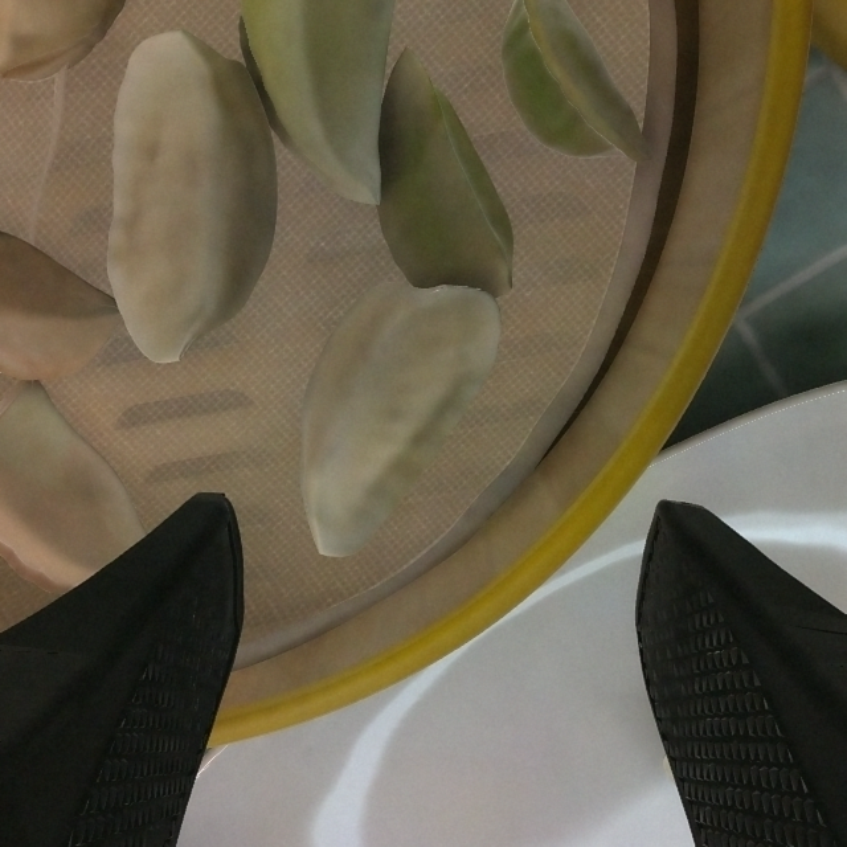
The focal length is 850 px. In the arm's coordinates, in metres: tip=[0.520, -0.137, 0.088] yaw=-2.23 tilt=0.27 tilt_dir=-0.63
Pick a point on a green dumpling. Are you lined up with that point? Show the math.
Green dumpling: pixel (571, 114)
Spot straight below the gripper: (431, 451)
Error right in the image ~ 0.024 m
Error up in the image ~ 0.069 m
Image right, in the arm's axes = (cos(yaw), sin(yaw)) = (cos(-2.23), sin(-2.23)) = (-0.612, -0.790)
Image up, in the arm's axes = (-sin(yaw), cos(yaw)) = (0.790, -0.612)
Move = error right * image right + error up * image up = 0.024 * (-0.612, -0.790) + 0.069 * (0.790, -0.612) = (0.040, -0.061) m
New position = tip + move = (0.520, -0.137) + (0.040, -0.061) = (0.560, -0.198) m
Length of the move = sqrt(0.040**2 + (-0.061)**2) = 0.073 m
Lined up (within 0.02 m)? 0.073 >= 0.02, so no
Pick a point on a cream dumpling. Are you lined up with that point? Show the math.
Cream dumpling: pixel (422, 351)
Spot straight below the gripper: (431, 451)
Error right in the image ~ -0.003 m
Error up in the image ~ 0.025 m
Image right, in the arm's axes = (cos(yaw), sin(yaw)) = (cos(-2.23), sin(-2.23)) = (-0.612, -0.790)
Image up, in the arm's axes = (-sin(yaw), cos(yaw)) = (0.790, -0.612)
Move = error right * image right + error up * image up = -0.003 * (-0.612, -0.790) + 0.025 * (0.790, -0.612) = (0.022, -0.013) m
New position = tip + move = (0.520, -0.137) + (0.022, -0.013) = (0.542, -0.150) m
Length of the move = sqrt(0.022**2 + (-0.013)**2) = 0.026 m
Lined up (within 0.02 m)? 0.026 >= 0.02, so no
